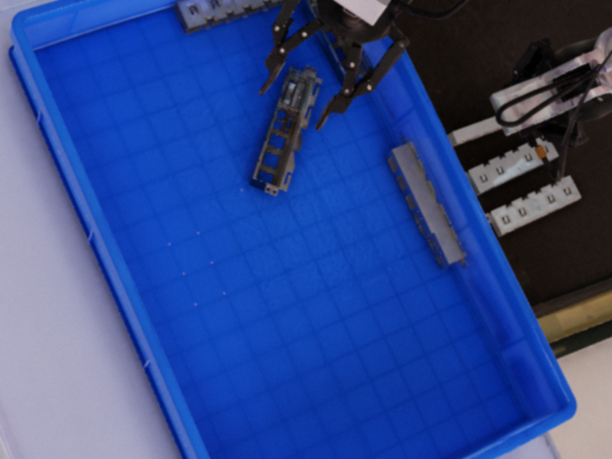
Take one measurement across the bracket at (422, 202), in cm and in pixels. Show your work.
Physical size ≈ 12.6 cm
Edge pixels: (396, 148), (452, 264)
Size in pixels = √((452 − 396)² + (264 − 148)²) = 129 px
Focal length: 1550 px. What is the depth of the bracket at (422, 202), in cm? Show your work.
Distance from the camera = focal length × physical size ÷ size in pixels = 1550 × 12.6 ÷ 129 = 151.4 cm
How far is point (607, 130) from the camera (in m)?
1.904
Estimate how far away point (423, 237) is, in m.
1.514
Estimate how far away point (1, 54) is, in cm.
143.8
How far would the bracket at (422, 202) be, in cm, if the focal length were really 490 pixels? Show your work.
Distance from the camera = focal length × physical size ÷ size in pixels = 490 × 12.6 ÷ 129 = 47.9 cm
